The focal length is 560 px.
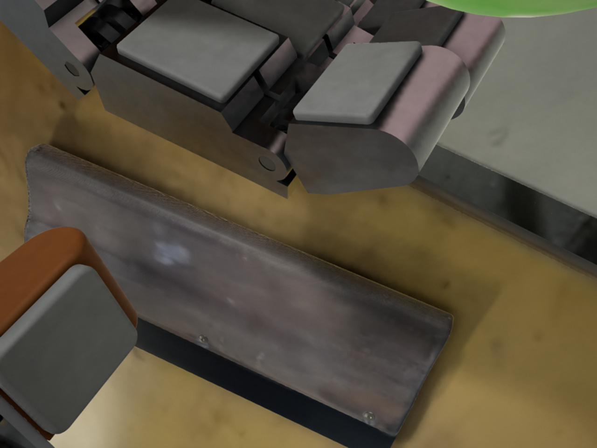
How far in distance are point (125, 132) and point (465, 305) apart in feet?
0.756

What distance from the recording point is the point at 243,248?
0.329m

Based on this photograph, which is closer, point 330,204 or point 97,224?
point 330,204

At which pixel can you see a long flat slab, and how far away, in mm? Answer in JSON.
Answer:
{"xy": [361, 371], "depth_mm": 340}

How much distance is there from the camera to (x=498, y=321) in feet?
1.041

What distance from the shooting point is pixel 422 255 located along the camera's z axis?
315mm

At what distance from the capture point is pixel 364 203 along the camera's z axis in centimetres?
31.4

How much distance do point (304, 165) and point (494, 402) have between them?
0.888 feet

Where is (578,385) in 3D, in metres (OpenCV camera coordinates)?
(0.160, 0.092, 0.318)

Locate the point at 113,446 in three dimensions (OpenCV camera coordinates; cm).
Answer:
(-16.3, 19.7, 49.1)

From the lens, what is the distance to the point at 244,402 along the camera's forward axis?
0.414m

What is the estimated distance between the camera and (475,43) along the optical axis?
0.142 m

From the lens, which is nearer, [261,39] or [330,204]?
[261,39]

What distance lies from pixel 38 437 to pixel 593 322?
287 millimetres

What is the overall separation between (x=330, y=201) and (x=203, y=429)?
234 millimetres

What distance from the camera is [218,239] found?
0.331 metres

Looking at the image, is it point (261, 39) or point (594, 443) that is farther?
point (594, 443)

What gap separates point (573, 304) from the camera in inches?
11.75
